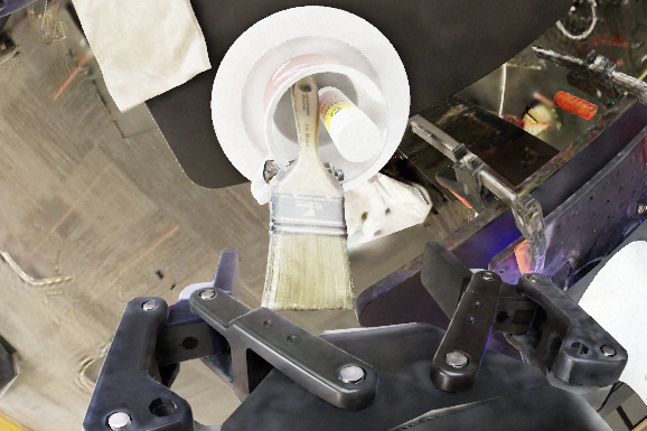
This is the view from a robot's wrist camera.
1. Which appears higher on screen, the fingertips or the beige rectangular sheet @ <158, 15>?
The beige rectangular sheet @ <158, 15>
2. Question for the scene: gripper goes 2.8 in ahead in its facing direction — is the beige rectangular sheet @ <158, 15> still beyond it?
Yep
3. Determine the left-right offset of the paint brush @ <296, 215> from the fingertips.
Left 0.4 in
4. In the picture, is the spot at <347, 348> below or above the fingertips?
Below
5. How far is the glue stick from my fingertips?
5.9 in
